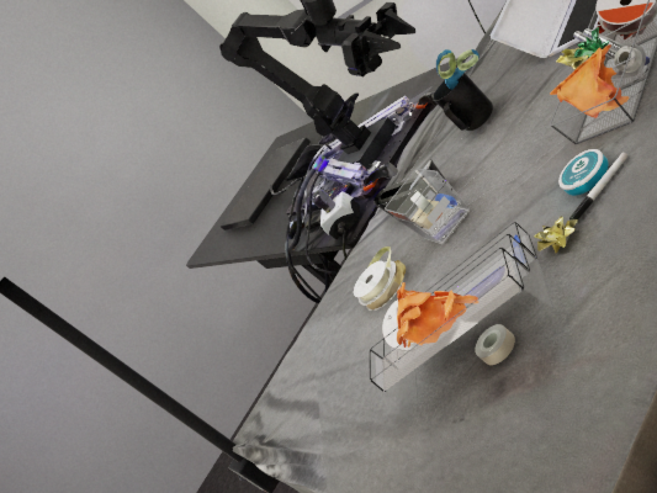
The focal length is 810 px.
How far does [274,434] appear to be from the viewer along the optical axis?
1.476 meters

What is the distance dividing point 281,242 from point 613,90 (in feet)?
3.608

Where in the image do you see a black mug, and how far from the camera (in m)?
(477, 106), 1.617 m

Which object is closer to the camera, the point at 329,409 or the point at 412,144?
the point at 329,409

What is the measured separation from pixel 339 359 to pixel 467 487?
0.515 meters

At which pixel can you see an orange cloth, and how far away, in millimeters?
(593, 80), 1265 millimeters

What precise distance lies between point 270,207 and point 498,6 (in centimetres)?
91.9

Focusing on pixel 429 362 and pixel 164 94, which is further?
pixel 164 94

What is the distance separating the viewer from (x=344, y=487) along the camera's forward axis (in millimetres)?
1190

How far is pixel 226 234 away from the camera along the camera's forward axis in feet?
8.699

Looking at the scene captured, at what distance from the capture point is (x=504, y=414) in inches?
40.08

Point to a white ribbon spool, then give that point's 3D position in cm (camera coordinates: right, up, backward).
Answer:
(367, 282), at (7.4, -6.8, -150.0)

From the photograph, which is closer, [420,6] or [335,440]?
[335,440]

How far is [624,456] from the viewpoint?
2.725 ft

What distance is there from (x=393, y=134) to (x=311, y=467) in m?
0.945

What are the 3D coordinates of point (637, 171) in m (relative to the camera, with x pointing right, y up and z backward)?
(0.439, 0.106, -1.132)

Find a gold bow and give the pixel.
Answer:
(554,237)

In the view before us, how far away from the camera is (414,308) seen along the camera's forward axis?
1073 mm

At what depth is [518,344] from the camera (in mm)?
1089

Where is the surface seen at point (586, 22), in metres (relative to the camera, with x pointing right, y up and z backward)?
(0.503, 0.437, -1.560)

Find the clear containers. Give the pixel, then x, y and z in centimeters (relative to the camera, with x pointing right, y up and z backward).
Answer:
[508,259], at (23.9, -1.7, -106.4)

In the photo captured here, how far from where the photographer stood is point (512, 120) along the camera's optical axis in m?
1.554
